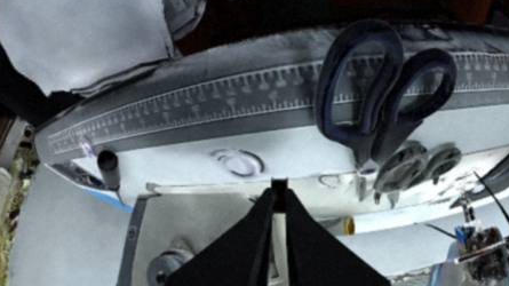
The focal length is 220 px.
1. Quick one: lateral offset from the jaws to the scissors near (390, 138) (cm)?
6.7 cm to the right
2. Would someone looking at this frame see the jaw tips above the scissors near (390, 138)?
No
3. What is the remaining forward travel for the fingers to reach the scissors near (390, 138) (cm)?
2.2 cm
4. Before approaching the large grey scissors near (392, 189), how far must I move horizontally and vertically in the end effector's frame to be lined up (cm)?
11.3 cm to the right, 5.8 cm down
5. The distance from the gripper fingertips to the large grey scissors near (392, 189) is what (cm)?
14.4 cm
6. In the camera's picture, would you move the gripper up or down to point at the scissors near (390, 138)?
Up
